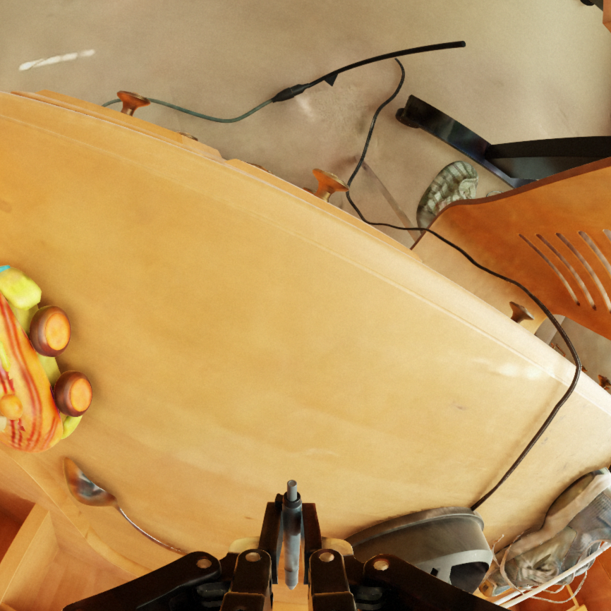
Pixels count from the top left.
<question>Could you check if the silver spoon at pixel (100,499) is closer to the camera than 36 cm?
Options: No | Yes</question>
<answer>Yes</answer>
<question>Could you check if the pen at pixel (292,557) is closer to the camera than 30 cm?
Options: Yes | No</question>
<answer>Yes</answer>
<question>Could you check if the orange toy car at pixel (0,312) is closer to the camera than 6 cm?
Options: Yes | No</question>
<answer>No</answer>
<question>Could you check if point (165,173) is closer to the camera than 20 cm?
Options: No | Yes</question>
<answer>Yes</answer>
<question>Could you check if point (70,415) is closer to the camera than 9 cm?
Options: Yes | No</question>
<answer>No</answer>
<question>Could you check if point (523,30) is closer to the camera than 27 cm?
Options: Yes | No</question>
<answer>No</answer>
